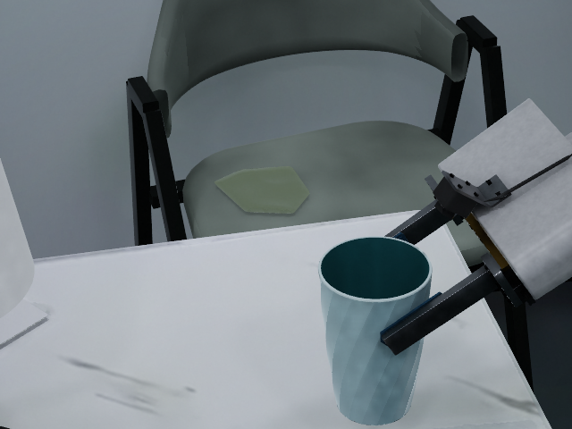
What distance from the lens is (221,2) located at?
2.240 meters

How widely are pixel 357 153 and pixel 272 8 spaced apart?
24.2cm

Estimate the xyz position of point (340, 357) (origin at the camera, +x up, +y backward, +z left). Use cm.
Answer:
(-10.7, -118.0, -4.0)

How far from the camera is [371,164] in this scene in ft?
7.375

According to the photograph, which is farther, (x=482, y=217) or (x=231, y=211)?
(x=231, y=211)

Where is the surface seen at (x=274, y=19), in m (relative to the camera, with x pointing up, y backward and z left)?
(0.282, -2.289, 0.016)

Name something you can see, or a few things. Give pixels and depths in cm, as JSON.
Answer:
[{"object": "flat olive-green sheet", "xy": [281, 181], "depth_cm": 219.8}, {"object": "cup", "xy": [397, 270], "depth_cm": 120.8}]

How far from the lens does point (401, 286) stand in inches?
47.71

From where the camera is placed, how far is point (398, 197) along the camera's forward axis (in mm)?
2172

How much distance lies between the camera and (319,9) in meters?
2.301

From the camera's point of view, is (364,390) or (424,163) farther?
(424,163)

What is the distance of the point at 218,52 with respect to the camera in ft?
7.422

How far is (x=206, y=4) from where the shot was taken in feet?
7.296

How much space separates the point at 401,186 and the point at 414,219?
0.987 meters

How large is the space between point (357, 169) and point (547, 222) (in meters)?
1.129

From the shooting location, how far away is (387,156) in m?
2.263

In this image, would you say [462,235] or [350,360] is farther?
[462,235]

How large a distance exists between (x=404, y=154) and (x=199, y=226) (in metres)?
0.335
